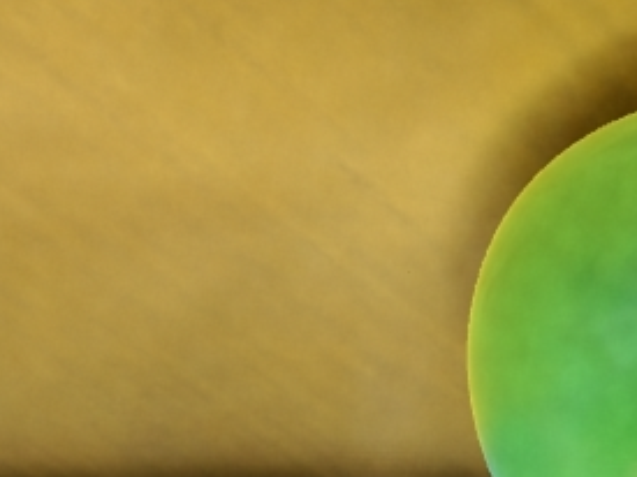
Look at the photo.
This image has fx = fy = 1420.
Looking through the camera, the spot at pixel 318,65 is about 0.230 m away.
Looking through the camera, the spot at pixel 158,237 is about 0.253 m away.
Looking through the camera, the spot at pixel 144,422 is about 0.278 m away.
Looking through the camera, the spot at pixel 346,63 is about 0.229 m away.
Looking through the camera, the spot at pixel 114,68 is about 0.235 m away.
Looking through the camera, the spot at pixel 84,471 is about 0.287 m away.
